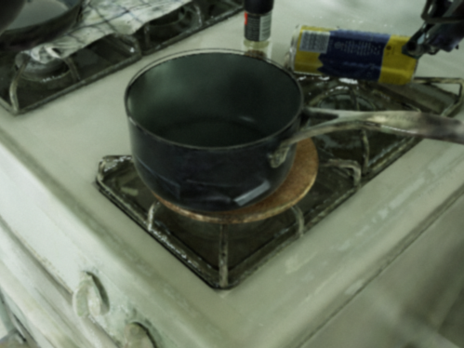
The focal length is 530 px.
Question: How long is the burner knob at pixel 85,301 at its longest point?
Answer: 2.0 inches

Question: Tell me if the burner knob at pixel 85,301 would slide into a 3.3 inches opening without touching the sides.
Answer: Yes

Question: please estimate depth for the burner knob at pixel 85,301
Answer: 22.2 inches

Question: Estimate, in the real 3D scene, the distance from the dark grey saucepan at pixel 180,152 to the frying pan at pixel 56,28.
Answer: 15.0 inches

